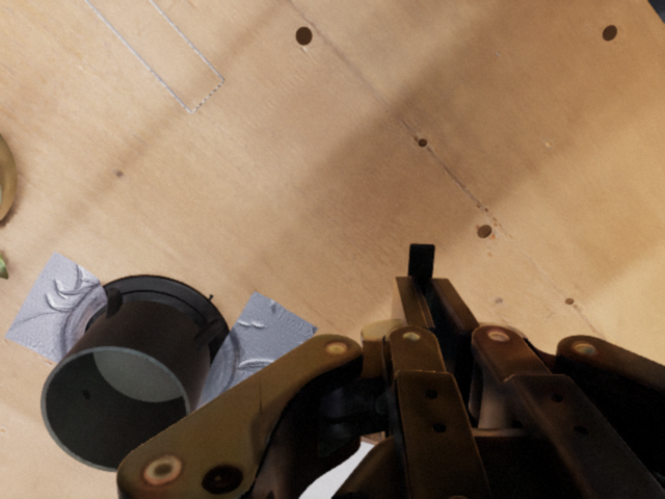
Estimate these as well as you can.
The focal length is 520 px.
For point (628,66) and point (151,443), whose distance to the camera is larger? Use a full sentence. Of point (628,66) and point (151,443), the one sitting further away is point (628,66).
How do point (645,89) and point (460,353) compare, which is closer to the camera? Use a full sentence. Checking point (645,89) against point (460,353), the one with less depth is point (460,353).
Ranking point (542,94) and point (514,368) by distance from the camera, which comes out farther? Use a full sentence. Measured from the camera, the farther of point (542,94) and point (514,368) is point (542,94).
